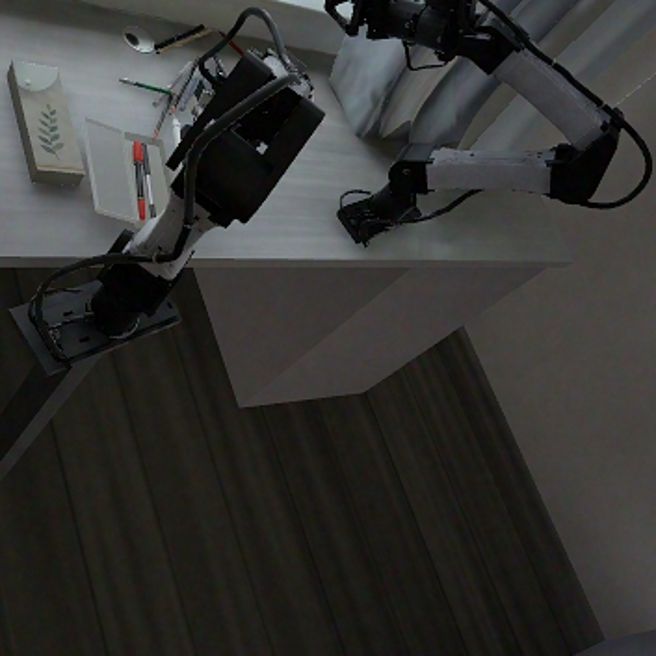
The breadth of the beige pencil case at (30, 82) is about 7.7 cm.
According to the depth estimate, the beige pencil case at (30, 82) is 112.5 cm from the camera.
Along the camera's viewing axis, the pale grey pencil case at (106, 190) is 112.7 cm out.
